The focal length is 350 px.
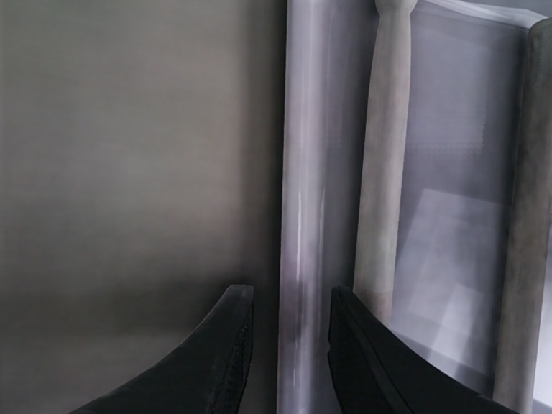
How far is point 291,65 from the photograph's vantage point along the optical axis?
4.56 inches

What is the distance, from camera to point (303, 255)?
12.2 cm

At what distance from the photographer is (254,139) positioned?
0.418 ft

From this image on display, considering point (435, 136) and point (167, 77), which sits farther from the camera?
point (435, 136)

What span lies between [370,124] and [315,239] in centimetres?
4.6

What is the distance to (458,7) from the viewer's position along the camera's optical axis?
0.147 metres

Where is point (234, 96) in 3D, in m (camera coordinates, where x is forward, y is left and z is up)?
(0.124, 0.015, 0.039)

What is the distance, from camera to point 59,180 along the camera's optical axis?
10.9 centimetres

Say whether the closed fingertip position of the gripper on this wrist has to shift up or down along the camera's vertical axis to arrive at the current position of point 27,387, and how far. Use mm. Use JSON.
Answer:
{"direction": "down", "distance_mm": 19}

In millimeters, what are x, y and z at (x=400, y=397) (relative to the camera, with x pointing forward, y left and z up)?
(62, -22, -34)

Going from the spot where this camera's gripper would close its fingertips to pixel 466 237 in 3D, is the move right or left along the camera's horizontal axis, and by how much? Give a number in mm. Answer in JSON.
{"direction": "right", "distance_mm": 80}

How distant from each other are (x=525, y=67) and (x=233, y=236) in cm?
14.7

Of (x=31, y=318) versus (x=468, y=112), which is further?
(x=468, y=112)

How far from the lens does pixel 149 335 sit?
120 mm

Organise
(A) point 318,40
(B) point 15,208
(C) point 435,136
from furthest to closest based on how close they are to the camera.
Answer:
(C) point 435,136 > (A) point 318,40 > (B) point 15,208

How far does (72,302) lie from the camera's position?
0.112 m

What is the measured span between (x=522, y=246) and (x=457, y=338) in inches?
1.92

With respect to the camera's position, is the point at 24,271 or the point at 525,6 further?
the point at 525,6

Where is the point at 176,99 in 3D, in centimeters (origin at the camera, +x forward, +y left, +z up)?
(11.8, 3.4, 3.6)

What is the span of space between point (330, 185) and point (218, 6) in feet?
0.244

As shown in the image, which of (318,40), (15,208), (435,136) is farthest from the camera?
(435,136)

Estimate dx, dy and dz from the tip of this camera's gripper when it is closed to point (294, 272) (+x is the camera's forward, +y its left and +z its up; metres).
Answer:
(0.001, -0.001, 0.014)

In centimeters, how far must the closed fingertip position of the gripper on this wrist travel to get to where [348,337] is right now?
3.0

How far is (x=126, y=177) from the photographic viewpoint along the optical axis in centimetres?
11.5

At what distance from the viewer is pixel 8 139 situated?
0.104 metres

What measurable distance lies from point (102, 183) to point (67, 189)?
10 millimetres

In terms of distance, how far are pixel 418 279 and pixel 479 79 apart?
0.299 ft
